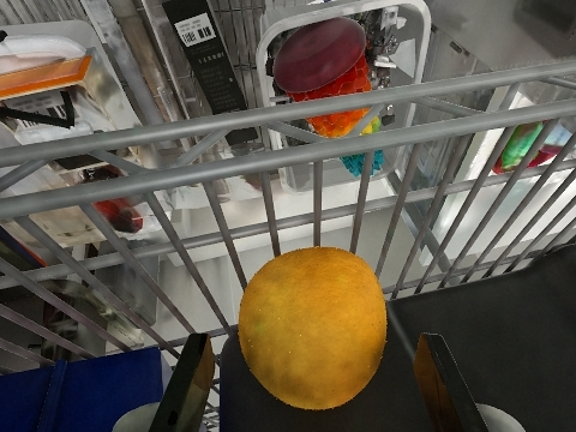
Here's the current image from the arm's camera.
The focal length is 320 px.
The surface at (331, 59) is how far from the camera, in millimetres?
449 mm

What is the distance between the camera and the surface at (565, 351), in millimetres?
191 mm

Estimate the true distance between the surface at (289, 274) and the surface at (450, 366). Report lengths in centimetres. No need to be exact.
6 cm

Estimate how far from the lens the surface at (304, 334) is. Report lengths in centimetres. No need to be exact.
11 cm

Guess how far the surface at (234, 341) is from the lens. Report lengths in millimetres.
198 mm

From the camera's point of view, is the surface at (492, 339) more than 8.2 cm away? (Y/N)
Y

